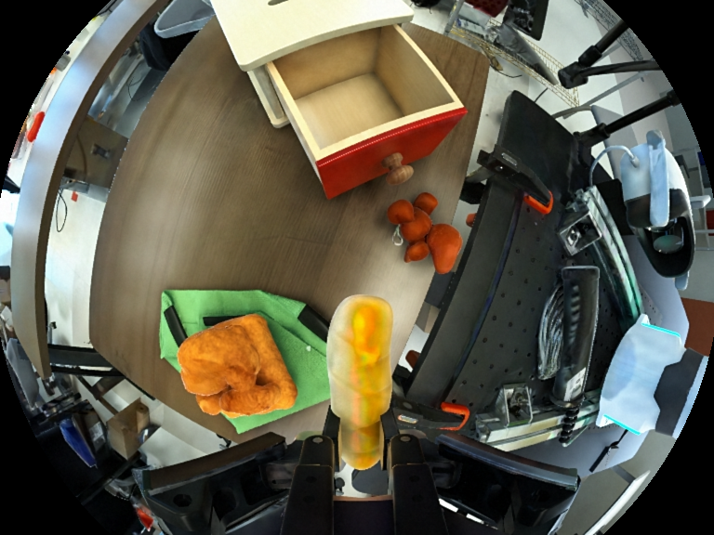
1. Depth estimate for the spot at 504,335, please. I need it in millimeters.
Roughly 234 mm.
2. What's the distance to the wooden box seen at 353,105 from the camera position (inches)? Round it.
Roughly 9 in.
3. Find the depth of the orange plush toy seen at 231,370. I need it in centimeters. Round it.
Roughly 17 cm.
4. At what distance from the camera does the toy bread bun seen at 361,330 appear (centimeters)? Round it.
Roughly 11 cm.
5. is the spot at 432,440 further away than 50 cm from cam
Nope.
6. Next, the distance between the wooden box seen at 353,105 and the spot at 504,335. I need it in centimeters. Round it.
Roughly 29 cm.
